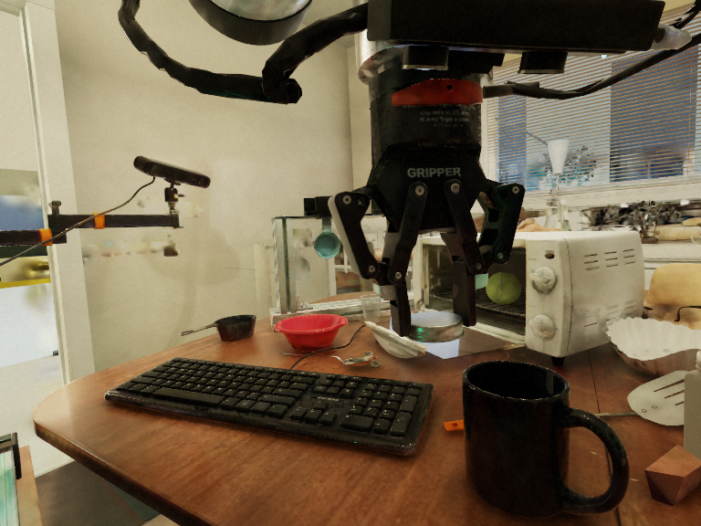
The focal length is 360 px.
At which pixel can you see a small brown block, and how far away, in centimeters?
[678, 482], 29.0 centimeters

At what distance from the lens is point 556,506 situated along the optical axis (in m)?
0.281

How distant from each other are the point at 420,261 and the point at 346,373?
13.94 inches

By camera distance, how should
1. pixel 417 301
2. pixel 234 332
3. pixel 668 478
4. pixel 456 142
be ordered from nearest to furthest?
pixel 456 142 → pixel 668 478 → pixel 234 332 → pixel 417 301

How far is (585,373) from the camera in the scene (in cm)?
54.1

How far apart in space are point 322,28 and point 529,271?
52.4 cm

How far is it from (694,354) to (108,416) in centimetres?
77.6

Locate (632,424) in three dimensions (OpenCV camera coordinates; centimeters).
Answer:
(31.1, 17.8, 40.2)

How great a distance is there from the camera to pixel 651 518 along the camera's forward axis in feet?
0.908

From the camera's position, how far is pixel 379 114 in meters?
0.234

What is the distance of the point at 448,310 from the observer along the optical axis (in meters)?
0.869

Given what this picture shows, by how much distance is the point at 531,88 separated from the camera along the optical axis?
9.97 inches

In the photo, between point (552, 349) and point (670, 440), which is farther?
point (552, 349)

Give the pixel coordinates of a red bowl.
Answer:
(315, 333)

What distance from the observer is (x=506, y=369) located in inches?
13.75

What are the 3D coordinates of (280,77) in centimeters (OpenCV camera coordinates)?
(-3.1, -8.3, 16.2)

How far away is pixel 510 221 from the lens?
10.20 inches

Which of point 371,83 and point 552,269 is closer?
point 371,83

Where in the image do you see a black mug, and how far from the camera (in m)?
[517, 455], 0.278 m

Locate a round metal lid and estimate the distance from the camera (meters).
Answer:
[446,327], 0.249 meters

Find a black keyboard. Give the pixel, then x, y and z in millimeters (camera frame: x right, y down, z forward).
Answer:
[276, 399], at (-95, 174, 466)

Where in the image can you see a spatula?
(655,412)

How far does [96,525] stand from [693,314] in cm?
185.6
